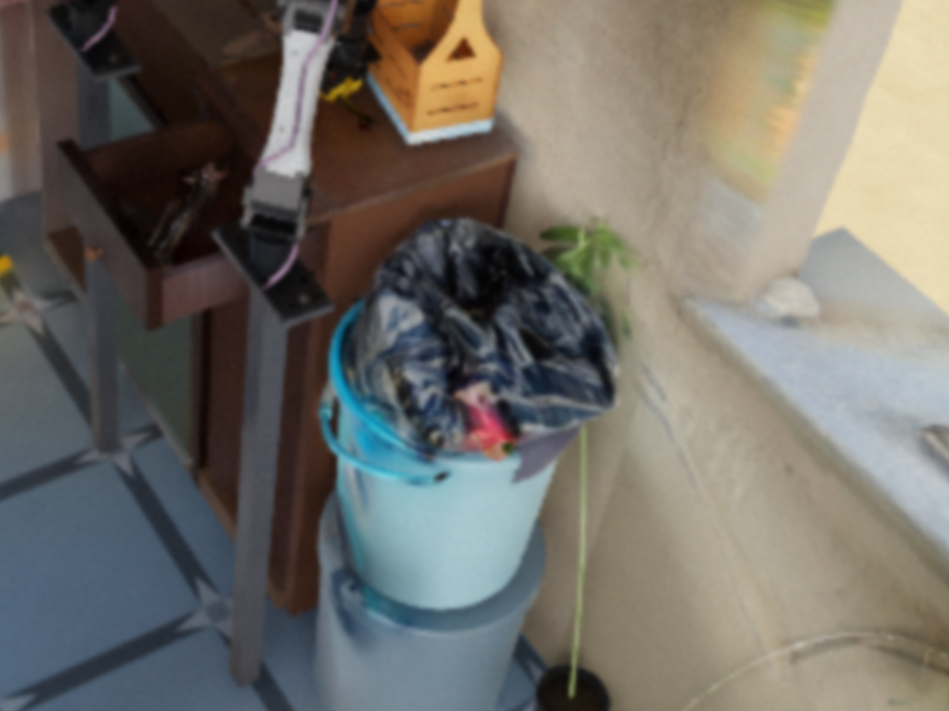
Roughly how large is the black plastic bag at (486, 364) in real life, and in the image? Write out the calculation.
Real size ≈ 38.0 cm
Edges: (382, 260), (569, 447)
Size in pixels = √((569 - 382)² + (447 - 260)²) = 264 px
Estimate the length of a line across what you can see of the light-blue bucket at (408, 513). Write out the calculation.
Real size ≈ 42.4 cm
Edges: (319, 403), (516, 569)
Size in pixels = √((516 - 319)² + (569 - 403)²) = 258 px
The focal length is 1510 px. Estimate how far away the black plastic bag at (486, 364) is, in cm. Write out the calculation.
Depth = focal length × real size / size in pixels = 1510 × 38.0 / 264 = 217.3 cm
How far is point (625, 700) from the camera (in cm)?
262.4
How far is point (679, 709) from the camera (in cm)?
247.9
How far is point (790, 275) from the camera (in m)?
2.173
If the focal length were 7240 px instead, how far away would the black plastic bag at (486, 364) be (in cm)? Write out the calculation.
Depth = focal length × real size / size in pixels = 7240 × 38.0 / 264 = 1042.1 cm
